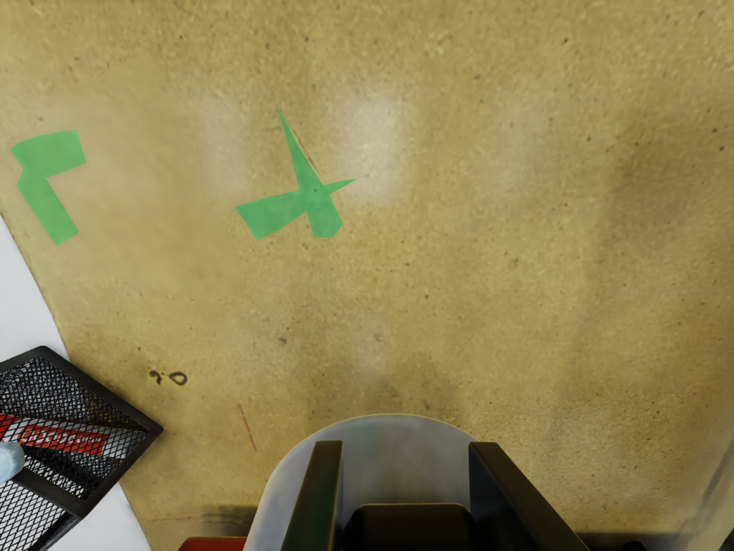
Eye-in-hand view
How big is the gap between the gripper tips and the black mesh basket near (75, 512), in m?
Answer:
0.222 m.
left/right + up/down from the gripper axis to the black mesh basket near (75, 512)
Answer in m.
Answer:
0.186 m to the left and 0.084 m down.
